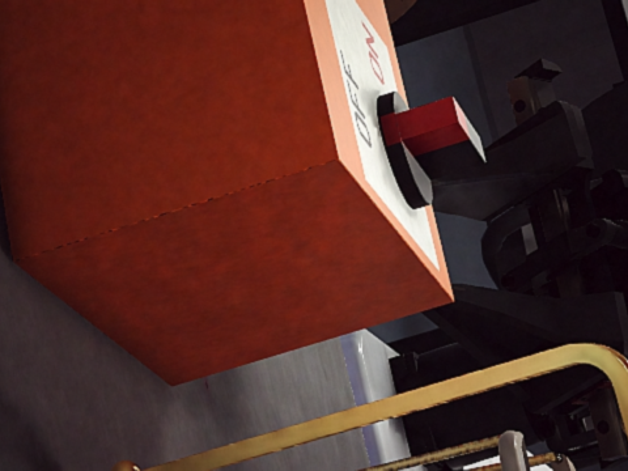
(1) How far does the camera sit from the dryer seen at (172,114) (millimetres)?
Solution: 770 mm
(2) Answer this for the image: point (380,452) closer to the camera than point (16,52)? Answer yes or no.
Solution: No
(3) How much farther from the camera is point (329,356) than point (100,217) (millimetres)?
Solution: 395 mm
